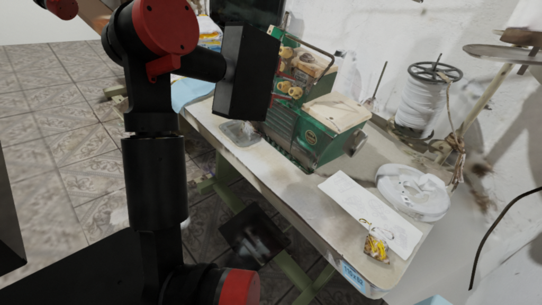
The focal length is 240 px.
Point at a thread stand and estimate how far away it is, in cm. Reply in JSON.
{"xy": [528, 61], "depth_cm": 26.4}
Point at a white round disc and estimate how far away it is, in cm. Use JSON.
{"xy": [426, 205], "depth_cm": 53.6}
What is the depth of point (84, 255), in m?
0.806
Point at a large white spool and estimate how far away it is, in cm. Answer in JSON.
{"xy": [423, 105], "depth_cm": 59.7}
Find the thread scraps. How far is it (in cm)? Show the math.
Location: (379, 245)
Edges: (367, 255), (380, 228)
Apparent size = √((380 - 367)² + (255 - 228)²) = 30 px
Physical size ≈ 5.4 cm
Distance from the camera = focal length · physical size / apparent size = 240 · 5.4 / 30 = 43.2 cm
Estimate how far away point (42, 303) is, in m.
0.695
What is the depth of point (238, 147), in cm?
59.3
